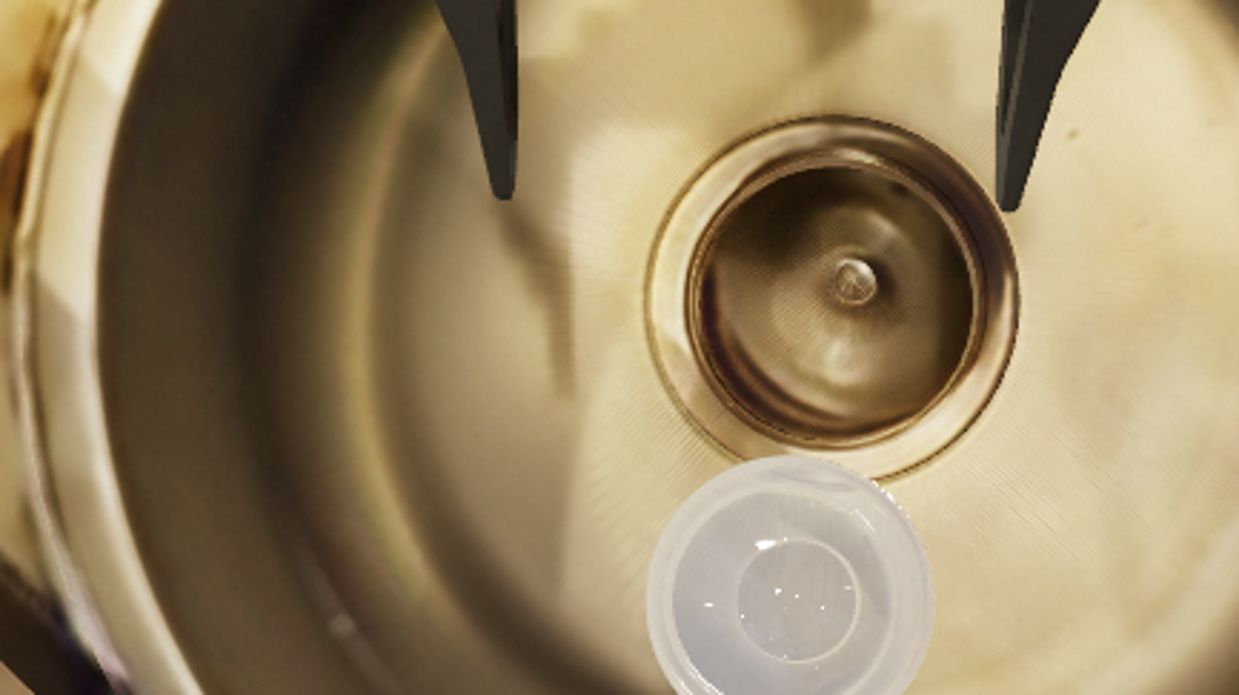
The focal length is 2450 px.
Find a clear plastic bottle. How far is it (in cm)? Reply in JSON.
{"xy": [733, 624], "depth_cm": 53.1}
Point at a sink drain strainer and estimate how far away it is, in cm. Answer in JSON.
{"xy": [848, 333], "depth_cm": 73.1}
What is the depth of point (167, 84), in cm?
59.9
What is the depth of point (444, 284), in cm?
73.5
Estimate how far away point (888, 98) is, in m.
0.738
